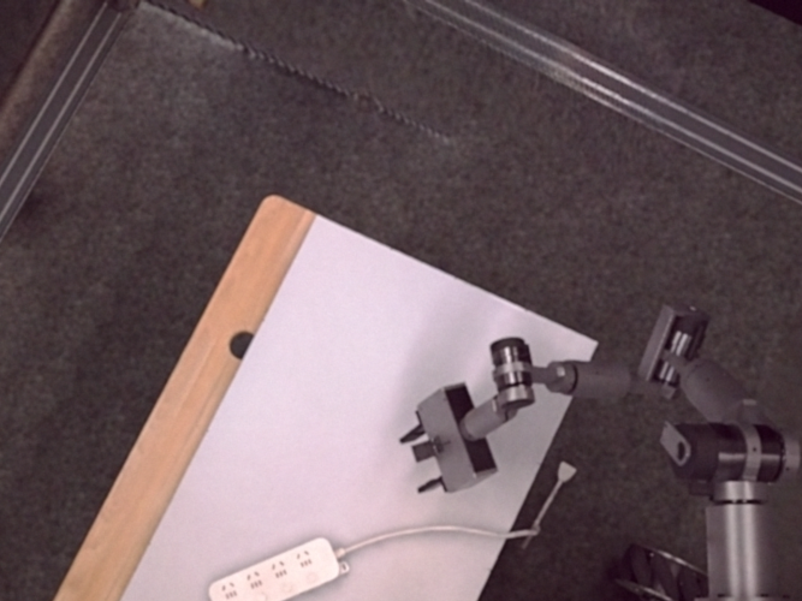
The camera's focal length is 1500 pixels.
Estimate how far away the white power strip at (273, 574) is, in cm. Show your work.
Physical size ≈ 6.8 cm
Opposite edges: (267, 560), (285, 600)
Apparent size = √((285 − 267)² + (600 − 560)²) = 44 px
Distance = focal length × physical size ÷ apparent size = 1500 × 6.8 ÷ 44 = 231.8 cm
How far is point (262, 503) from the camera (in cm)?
238.3
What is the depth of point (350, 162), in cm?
315.2
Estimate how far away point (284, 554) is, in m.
2.336
